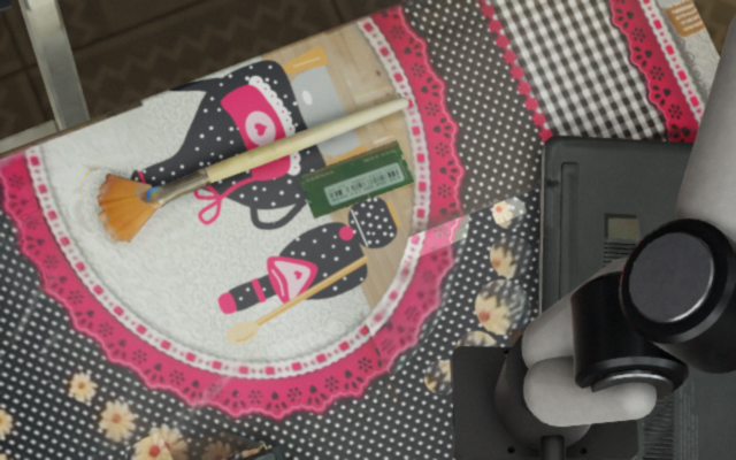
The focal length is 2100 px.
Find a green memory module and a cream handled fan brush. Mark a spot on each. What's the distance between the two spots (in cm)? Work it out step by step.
Green memory module: at (334, 181), depth ≈ 135.6 cm
Cream handled fan brush: at (119, 214), depth ≈ 133.7 cm
Difference in the image plane ≈ 13.8 cm
Depth difference = 135.6 - 133.7 = 1.9 cm
Straight-line distance = √(difference in the image plane² + depth difference²) = √(13.8² + 1.9²) = 13.9 cm
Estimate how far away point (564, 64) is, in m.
1.386
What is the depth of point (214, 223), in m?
1.347
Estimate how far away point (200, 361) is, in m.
1.325
